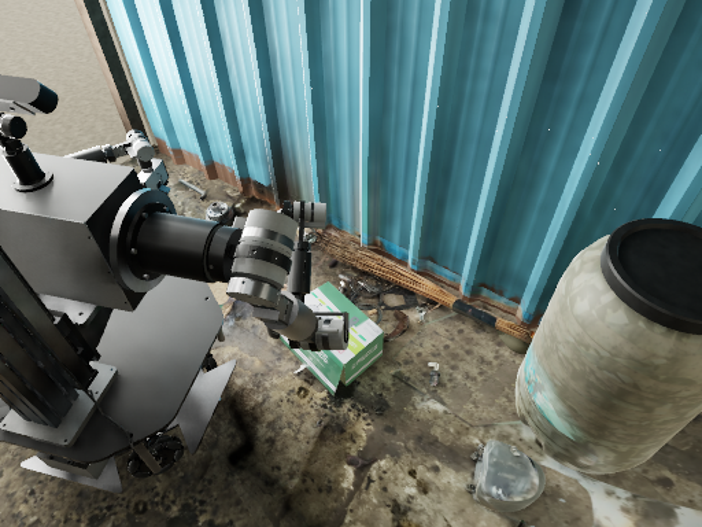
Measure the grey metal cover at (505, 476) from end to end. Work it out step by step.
Actual size ≈ 16.1 cm
Edges: (495, 510), (515, 447)
Size in pixels = sqrt((515 - 495)^2 + (510 - 447)^2) = 66 px
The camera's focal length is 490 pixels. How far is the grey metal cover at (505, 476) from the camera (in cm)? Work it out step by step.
Distance = focal length * actual size / size in pixels = 490 * 16.1 / 66 = 119.5 cm
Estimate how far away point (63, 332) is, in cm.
95.6
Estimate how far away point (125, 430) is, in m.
1.038
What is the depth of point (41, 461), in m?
1.188
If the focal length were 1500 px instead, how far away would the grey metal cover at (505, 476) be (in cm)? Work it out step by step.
Distance = focal length * actual size / size in pixels = 1500 * 16.1 / 66 = 365.9 cm
